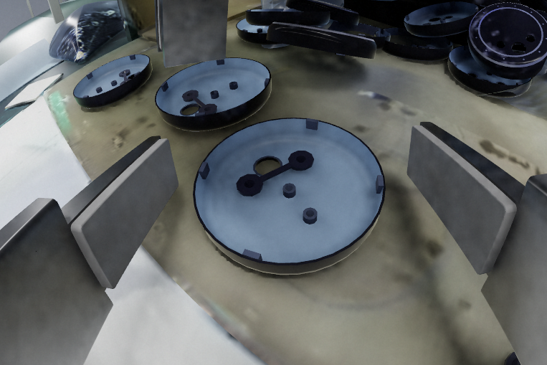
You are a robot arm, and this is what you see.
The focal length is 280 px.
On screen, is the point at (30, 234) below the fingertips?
Yes.
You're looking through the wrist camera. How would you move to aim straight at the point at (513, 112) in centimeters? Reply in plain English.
Shift it 14.2 centimetres to the right and 0.6 centimetres up.
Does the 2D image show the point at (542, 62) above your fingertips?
Yes.
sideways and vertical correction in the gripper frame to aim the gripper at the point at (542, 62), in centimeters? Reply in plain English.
In the gripper's own frame, pointing the fingers straight at the point at (542, 62) calls for a shift of 15.1 centimetres to the right and 4.2 centimetres up.
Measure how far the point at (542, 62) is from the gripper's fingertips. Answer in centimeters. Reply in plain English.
Approximately 16.4 centimetres.
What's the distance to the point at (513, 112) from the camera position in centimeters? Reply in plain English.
About 13.6 centimetres.
